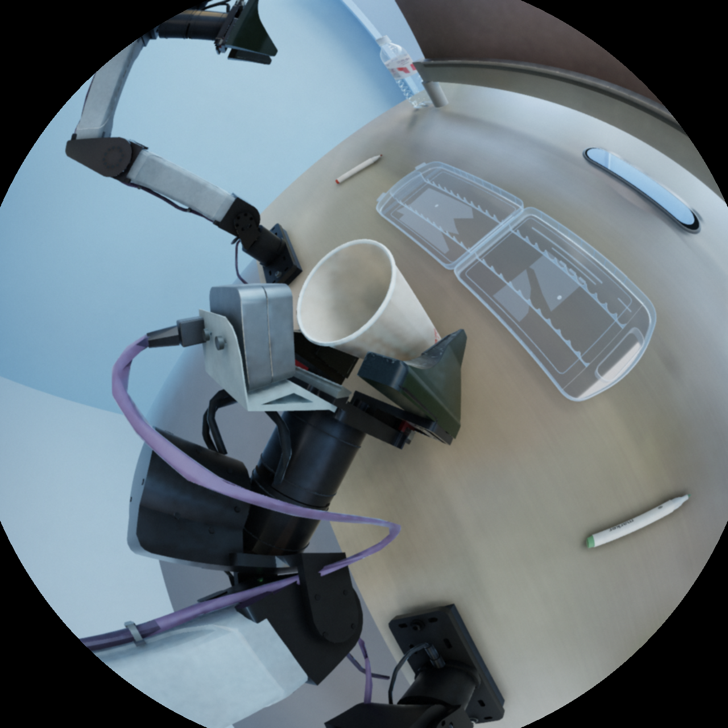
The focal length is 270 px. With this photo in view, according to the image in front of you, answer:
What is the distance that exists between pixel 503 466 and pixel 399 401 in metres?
0.161

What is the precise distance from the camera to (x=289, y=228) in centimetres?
55.9

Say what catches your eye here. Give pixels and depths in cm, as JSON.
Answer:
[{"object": "white paper cup", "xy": [363, 318], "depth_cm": 23.9}, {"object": "clear case", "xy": [593, 306], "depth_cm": 20.2}, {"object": "white marker", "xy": [596, 538], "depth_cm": 13.9}, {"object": "clear water bottle", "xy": [413, 91], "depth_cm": 41.1}]

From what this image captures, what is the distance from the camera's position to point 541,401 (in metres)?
0.216

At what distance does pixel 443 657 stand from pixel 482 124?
31.01 inches

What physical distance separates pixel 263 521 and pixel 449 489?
0.179 metres

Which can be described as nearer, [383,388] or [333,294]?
[383,388]

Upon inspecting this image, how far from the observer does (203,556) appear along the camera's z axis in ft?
0.300

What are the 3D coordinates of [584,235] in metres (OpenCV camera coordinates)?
(0.256, -0.149, 0.219)

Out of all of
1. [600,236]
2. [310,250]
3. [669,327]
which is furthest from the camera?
[310,250]

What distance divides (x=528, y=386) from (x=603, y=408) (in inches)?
3.17

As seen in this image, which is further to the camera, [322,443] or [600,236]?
[600,236]

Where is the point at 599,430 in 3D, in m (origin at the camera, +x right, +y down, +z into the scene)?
(0.211, 0.060, 0.176)

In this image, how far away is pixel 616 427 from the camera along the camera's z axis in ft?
0.546

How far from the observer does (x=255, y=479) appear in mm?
152

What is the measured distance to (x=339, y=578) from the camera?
4.77 inches

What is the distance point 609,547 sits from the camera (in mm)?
133

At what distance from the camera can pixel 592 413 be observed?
0.605 feet
